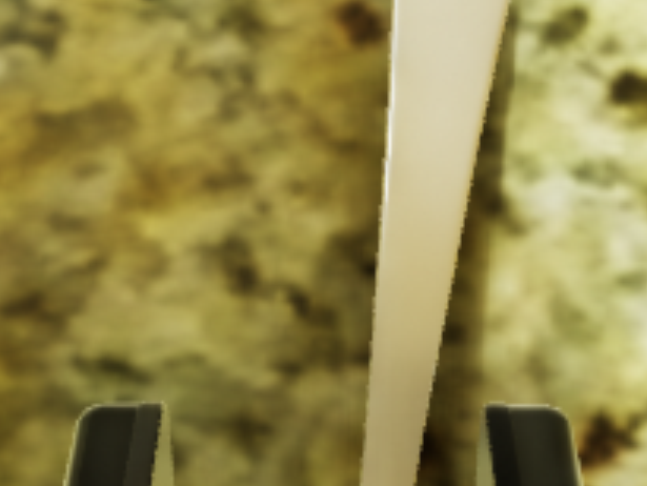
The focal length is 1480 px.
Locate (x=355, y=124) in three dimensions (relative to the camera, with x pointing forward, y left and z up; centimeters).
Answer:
(16.7, -0.4, 1.3)

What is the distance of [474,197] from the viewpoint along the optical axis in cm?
16.4

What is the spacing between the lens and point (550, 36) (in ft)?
0.56

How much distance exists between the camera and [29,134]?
6.59 inches

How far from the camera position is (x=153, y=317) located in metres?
0.16

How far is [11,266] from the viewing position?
0.16 meters

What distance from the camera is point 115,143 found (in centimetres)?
16.7

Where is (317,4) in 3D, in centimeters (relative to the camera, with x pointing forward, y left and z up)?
(17.2, 0.1, 2.8)

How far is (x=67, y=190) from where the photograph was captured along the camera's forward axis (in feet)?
0.54

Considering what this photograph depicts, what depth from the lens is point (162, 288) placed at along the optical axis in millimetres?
162

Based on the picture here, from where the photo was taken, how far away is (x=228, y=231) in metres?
0.16
